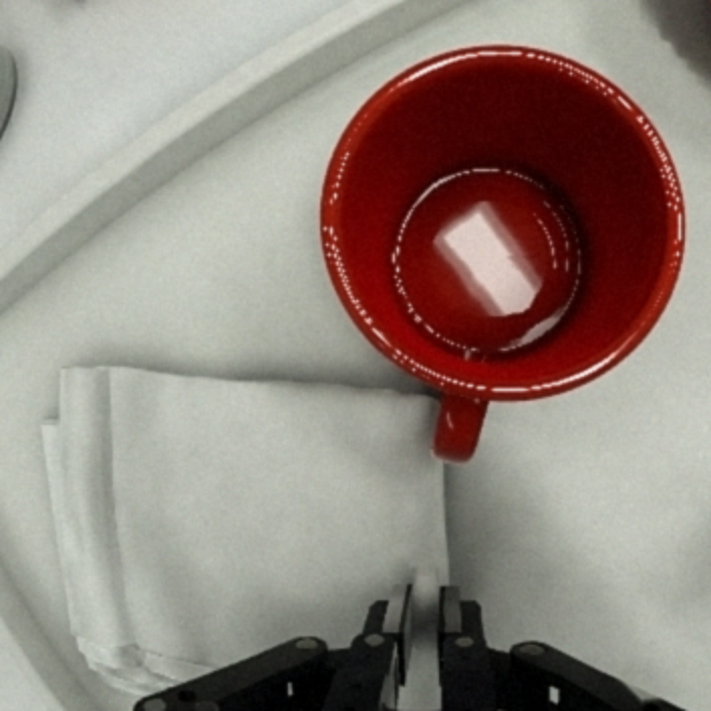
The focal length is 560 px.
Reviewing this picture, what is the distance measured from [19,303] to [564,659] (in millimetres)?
265

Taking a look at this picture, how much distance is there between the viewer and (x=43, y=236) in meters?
0.214

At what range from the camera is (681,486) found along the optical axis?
7.66 inches

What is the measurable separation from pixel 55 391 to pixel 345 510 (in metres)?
0.146

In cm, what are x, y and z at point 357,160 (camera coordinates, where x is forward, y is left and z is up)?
(13.6, 0.0, 4.9)

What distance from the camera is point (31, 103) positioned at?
0.249 m

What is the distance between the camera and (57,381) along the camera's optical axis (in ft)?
0.792

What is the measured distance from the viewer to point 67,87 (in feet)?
0.802

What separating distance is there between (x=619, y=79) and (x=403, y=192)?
10.5cm

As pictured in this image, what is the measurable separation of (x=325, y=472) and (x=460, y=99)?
0.455ft

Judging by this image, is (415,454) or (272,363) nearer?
(415,454)

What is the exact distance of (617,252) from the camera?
0.525ft

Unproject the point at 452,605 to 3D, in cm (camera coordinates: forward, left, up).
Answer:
(16.9, -2.8, -8.2)

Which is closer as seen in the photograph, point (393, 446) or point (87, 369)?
point (393, 446)

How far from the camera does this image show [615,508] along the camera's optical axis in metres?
0.200

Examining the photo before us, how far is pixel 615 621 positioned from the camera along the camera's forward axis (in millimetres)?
201
